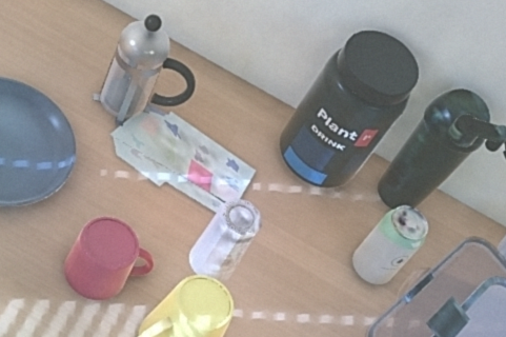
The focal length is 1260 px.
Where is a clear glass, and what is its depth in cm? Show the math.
Pixel: (219, 259)
Endpoints: (206, 227), (244, 251)
Size in pixels = √((244 − 206)² + (251 − 227)²) = 45 px
Physical size ≈ 6.4 cm
Distance from the camera = focal length × physical size ÷ size in pixels = 1260 × 6.4 ÷ 45 = 179.2 cm
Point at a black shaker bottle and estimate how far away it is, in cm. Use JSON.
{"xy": [446, 143], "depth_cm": 174.6}
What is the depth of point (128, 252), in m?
1.626
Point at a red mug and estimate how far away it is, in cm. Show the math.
Pixel: (94, 252)
Endpoints: (67, 282), (136, 235)
Size in pixels = √((136 − 67)² + (282 − 235)²) = 83 px
Physical size ≈ 11.3 cm
Distance from the camera = focal length × physical size ÷ size in pixels = 1260 × 11.3 ÷ 83 = 171.5 cm
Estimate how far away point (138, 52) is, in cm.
172.4
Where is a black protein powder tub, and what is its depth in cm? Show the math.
Pixel: (332, 134)
Endpoints: (300, 100), (374, 149)
Size in pixels = √((374 − 300)² + (149 − 100)²) = 89 px
Physical size ≈ 12.8 cm
Distance from the camera = focal length × physical size ÷ size in pixels = 1260 × 12.8 ÷ 89 = 181.2 cm
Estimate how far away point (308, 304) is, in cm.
176.3
